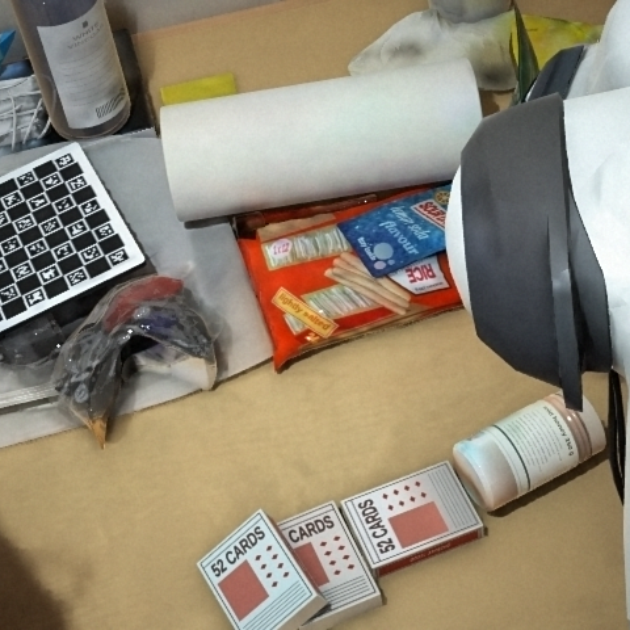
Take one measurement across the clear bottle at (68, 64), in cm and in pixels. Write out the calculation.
Actual size ≈ 8.0 cm
Opposite edges: (35, 76), (116, 49)
Size in pixels = √((116 − 35)² + (76 − 49)²) = 85 px
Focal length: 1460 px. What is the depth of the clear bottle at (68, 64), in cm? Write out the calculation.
Distance from the camera = focal length × actual size ÷ size in pixels = 1460 × 8.0 ÷ 85 = 137.4 cm
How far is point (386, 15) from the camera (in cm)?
152.1
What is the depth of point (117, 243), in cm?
129.6
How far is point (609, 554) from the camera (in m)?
1.08
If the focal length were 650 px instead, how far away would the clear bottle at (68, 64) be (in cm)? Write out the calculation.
Distance from the camera = focal length × actual size ÷ size in pixels = 650 × 8.0 ÷ 85 = 61.2 cm
